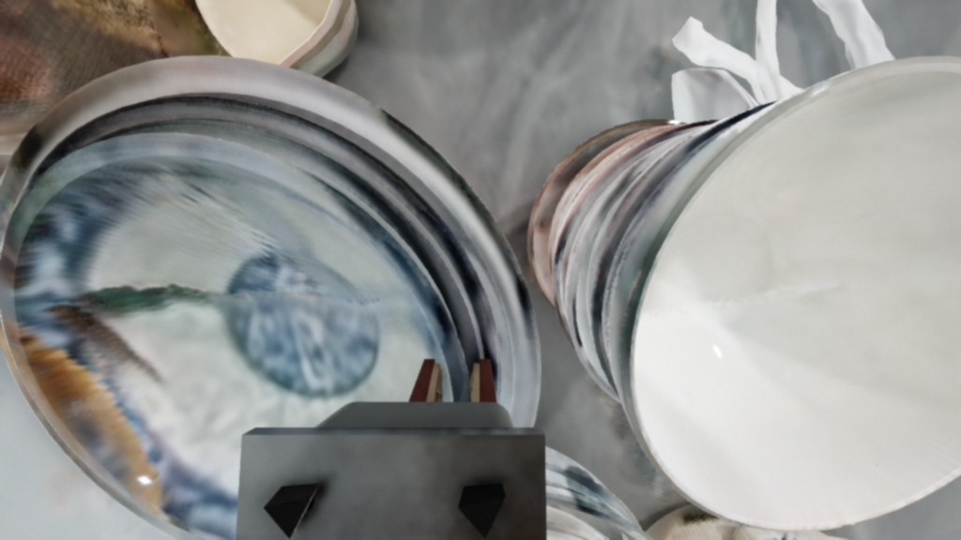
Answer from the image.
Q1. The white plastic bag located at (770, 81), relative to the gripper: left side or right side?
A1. My answer: right.

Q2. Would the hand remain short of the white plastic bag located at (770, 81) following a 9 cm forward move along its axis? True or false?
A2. true

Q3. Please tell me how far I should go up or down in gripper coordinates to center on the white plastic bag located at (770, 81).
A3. You'd move 11.4 cm up.

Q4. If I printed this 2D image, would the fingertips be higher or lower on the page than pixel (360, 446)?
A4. In the 2D image, the fingertips appear higher than pixel (360, 446).

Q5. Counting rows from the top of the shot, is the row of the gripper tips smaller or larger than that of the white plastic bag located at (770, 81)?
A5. The row number is larger for the gripper tips.

